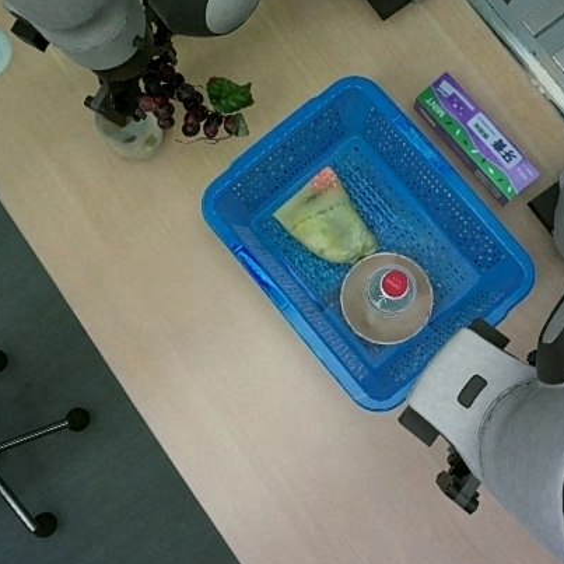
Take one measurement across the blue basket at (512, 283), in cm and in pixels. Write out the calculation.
Physical span ≈ 27.3 cm
Edge pixels: (281, 312), (454, 169)
Apparent span = √((454 - 281)² + (312 - 169)²) = 224 px
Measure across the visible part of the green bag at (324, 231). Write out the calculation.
Physical span ≈ 8.5 cm
Edge pixels: (307, 247), (354, 206)
Apparent span = √((354 - 307)² + (247 - 206)²) = 62 px
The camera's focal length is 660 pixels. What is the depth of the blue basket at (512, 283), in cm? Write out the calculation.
Depth = focal length × physical span / apparent span = 660 × 27.3 / 224 = 80.4 cm
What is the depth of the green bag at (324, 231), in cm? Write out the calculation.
Depth = focal length × physical span / apparent span = 660 × 8.5 / 62 = 90.5 cm
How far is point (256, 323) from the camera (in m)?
0.899
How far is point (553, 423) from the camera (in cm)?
29.9
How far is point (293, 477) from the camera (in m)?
0.872
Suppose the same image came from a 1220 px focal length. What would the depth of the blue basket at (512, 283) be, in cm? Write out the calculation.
Depth = focal length × physical span / apparent span = 1220 × 27.3 / 224 = 148.7 cm
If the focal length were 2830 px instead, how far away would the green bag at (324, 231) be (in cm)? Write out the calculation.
Depth = focal length × physical span / apparent span = 2830 × 8.5 / 62 = 388.0 cm
